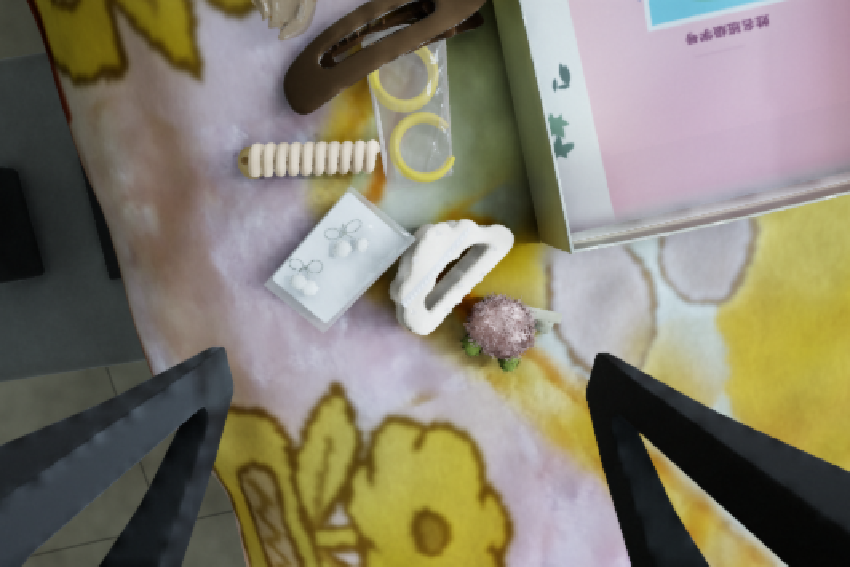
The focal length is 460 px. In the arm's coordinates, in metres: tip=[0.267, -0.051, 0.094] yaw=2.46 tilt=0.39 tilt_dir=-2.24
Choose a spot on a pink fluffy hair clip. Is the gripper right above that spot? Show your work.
Pink fluffy hair clip: at (510, 325)
Spot straight below the gripper: (411, 286)
Error right in the picture ≈ 0.054 m
Error up in the picture ≈ -0.022 m
Picture right, in the arm's axes = (cos(yaw), sin(yaw)) = (cos(2.46), sin(2.46)) = (-0.777, 0.630)
Picture up, in the arm's axes = (-sin(yaw), cos(yaw)) = (-0.630, -0.777)
Move = error right × picture right + error up × picture up = 0.054 × (-0.777, 0.630) + (-0.022) × (-0.630, -0.777) = (-0.028, 0.051) m
Target = tip + move = (0.267, -0.051) + (-0.028, 0.051) = (0.239, 0.000) m
Distance to move = √((-0.028)² + 0.051²) = 0.058 m
Lined up (within 0.02 m)? 0.058 ≥ 0.02, so no
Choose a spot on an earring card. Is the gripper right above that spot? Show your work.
Earring card: at (360, 249)
Spot straight below the gripper: (411, 286)
Error right in the picture ≈ -0.027 m
Error up in the picture ≈ 0.018 m
Picture right, in the arm's axes = (cos(yaw), sin(yaw)) = (cos(2.46), sin(2.46)) = (-0.777, 0.630)
Picture up, in the arm's axes = (-sin(yaw), cos(yaw)) = (-0.630, -0.777)
Move = error right × picture right + error up × picture up = -0.027 × (-0.777, 0.630) + 0.018 × (-0.630, -0.777) = (0.010, -0.031) m
Target = tip + move = (0.267, -0.051) + (0.010, -0.031) = (0.277, -0.082) m
Distance to move = √(0.010² + (-0.031)²) = 0.033 m
Lined up (within 0.02 m)? 0.033 ≥ 0.02, so no
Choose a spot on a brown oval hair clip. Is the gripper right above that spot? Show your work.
Brown oval hair clip: at (325, 82)
Spot straight below the gripper: (411, 286)
Error right in the picture ≈ -0.045 m
Error up in the picture ≈ 0.101 m
Picture right, in the arm's axes = (cos(yaw), sin(yaw)) = (cos(2.46), sin(2.46)) = (-0.777, 0.630)
Picture up, in the arm's axes = (-sin(yaw), cos(yaw)) = (-0.630, -0.777)
Move = error right × picture right + error up × picture up = -0.045 × (-0.777, 0.630) + 0.101 × (-0.630, -0.777) = (-0.029, -0.107) m
Target = tip + move = (0.267, -0.051) + (-0.029, -0.107) = (0.238, -0.158) m
Distance to move = √((-0.029)² + (-0.107)²) = 0.111 m
Lined up (within 0.02 m)? 0.111 ≥ 0.02, so no
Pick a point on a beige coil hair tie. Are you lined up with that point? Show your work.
Beige coil hair tie: at (328, 160)
Spot straight below the gripper: (411, 286)
Error right in the picture ≈ -0.044 m
Error up in the picture ≈ 0.064 m
Picture right, in the arm's axes = (cos(yaw), sin(yaw)) = (cos(2.46), sin(2.46)) = (-0.777, 0.630)
Picture up, in the arm's axes = (-sin(yaw), cos(yaw)) = (-0.630, -0.777)
Move = error right × picture right + error up × picture up = -0.044 × (-0.777, 0.630) + 0.064 × (-0.630, -0.777) = (-0.006, -0.077) m
Target = tip + move = (0.267, -0.051) + (-0.006, -0.077) = (0.261, -0.128) m
Distance to move = √((-0.006)² + (-0.077)²) = 0.077 m
Lined up (within 0.02 m)? 0.077 ≥ 0.02, so no
